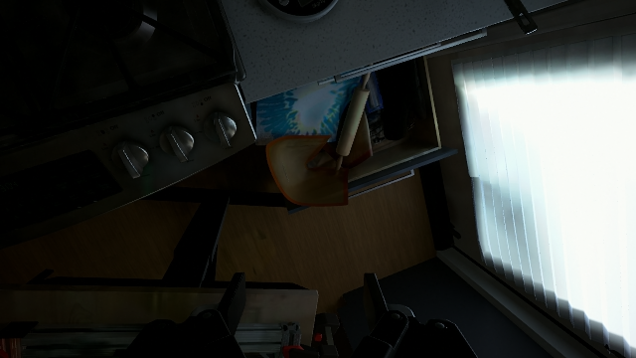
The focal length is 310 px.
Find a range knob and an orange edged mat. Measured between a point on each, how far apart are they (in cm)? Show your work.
Range knob: pixel (227, 127), depth ≈ 48.8 cm
Orange edged mat: pixel (289, 150), depth ≈ 116.2 cm
Offset across the image ≈ 4.4 cm
Depth offset = 116.2 − 48.8 = 67.4 cm
Total distance = √(offset across the image² + depth offset²) = √(4.4² + 67.4²) = 67.5 cm
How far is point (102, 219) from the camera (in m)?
1.369
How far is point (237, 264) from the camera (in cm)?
154.9
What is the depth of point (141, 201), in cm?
138.3
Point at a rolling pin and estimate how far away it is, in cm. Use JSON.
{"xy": [346, 140], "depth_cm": 120.9}
